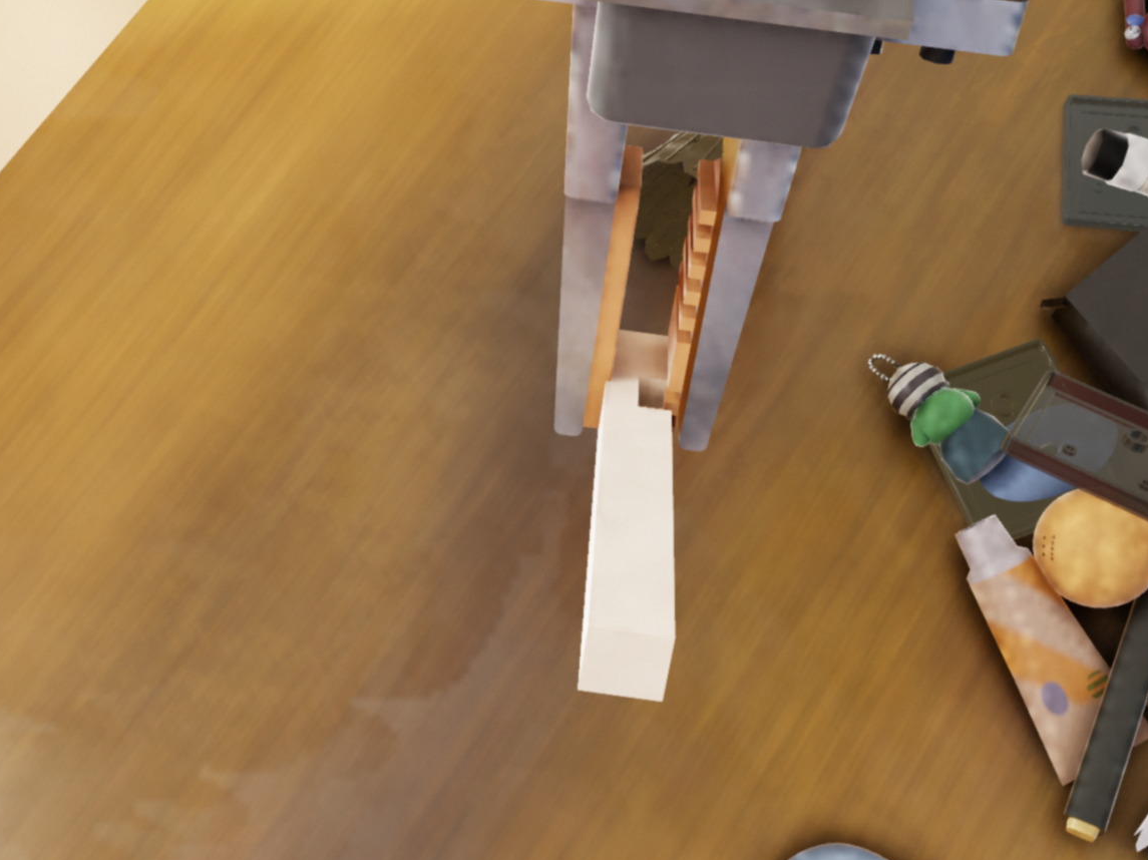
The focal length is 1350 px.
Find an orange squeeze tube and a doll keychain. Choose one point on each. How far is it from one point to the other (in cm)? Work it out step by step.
Orange squeeze tube: at (1064, 701), depth ≈ 42.6 cm
Doll keychain: at (964, 446), depth ≈ 44.4 cm
Offset across the image ≈ 8.4 cm
Depth offset = 44.4 - 42.6 = 1.8 cm
Straight-line distance = √(offset across the image² + depth offset²) = √(8.4² + 1.8²) = 8.6 cm
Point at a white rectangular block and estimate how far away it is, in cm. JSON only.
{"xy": [626, 506], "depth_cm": 16.2}
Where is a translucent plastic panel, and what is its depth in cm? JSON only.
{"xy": [1128, 435], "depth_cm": 44.2}
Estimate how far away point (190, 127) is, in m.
0.548
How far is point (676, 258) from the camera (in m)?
0.504
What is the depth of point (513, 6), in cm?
55.4
